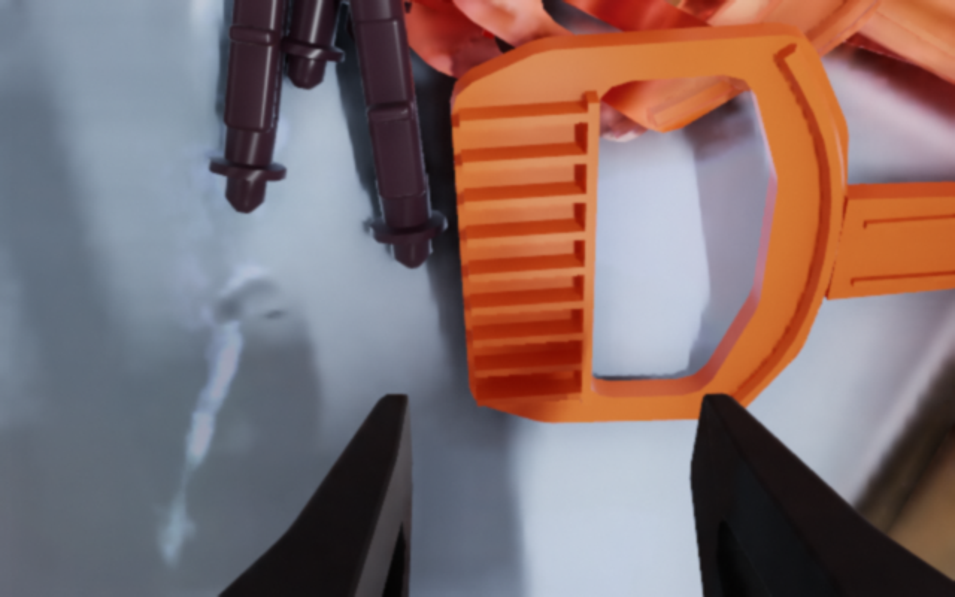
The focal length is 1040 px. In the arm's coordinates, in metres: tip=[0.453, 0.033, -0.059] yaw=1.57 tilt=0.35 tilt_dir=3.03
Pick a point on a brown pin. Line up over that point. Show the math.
Brown pin: at (405, 158)
Going straight down, the gripper lands at: (529, 342)
Gap right in the picture: about -0.018 m
Gap up in the picture: about 0.027 m
Picture right, in the arm's axes = (cos(yaw), sin(yaw)) = (cos(1.57), sin(1.57)) = (0.001, 1.000)
Picture up, in the arm's axes = (-sin(yaw), cos(yaw)) = (-1.000, 0.001)
Move = gap right * picture right + gap up * picture up = -0.018 * (0.001, 1.000) + 0.027 * (-1.000, 0.001) = (-0.027, -0.018) m
Goal = tip + move = (0.453, 0.033) + (-0.027, -0.018) = (0.426, 0.015) m
Length of the move = sqrt((-0.027)^2 + (-0.018)^2) = 0.032 m
Already lined up (within 0.02 m)? 0.032 >= 0.02, so no
